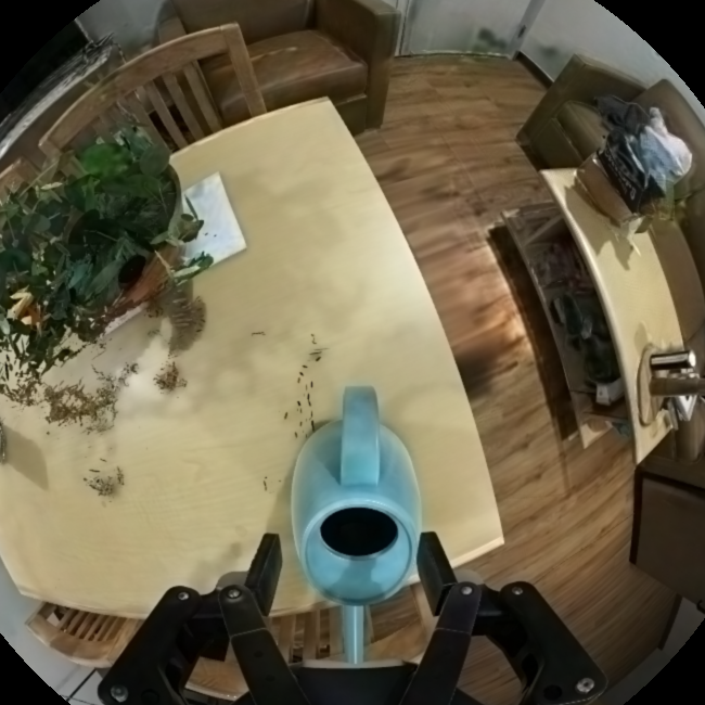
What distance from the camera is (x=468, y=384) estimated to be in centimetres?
108.6

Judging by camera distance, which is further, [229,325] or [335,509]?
[229,325]

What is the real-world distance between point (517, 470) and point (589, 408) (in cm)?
40.4

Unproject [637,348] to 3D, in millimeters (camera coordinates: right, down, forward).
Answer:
(951, -24, 695)

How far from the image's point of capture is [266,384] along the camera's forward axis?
34.3cm

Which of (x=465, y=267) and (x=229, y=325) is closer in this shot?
(x=229, y=325)

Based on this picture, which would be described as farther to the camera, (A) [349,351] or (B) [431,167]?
(B) [431,167]

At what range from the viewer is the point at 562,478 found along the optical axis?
1.065m

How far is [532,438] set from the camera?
1.076 m

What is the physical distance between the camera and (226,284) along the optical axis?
1.150ft

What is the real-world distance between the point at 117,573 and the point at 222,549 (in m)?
0.259

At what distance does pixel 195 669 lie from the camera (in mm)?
231

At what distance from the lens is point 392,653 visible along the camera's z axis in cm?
24.0

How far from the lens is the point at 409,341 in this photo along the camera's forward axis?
1.149 ft

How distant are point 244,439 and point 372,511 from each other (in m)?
0.177

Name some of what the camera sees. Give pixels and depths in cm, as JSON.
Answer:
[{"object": "blue watering can", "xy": [332, 496], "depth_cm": 18.2}, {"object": "wooden chair", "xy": [222, 45], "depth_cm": 32.4}, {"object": "plant", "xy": [127, 231], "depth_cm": 23.1}]

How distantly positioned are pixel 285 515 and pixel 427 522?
0.589 feet

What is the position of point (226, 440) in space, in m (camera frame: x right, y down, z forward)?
(-0.154, 0.107, 0.336)
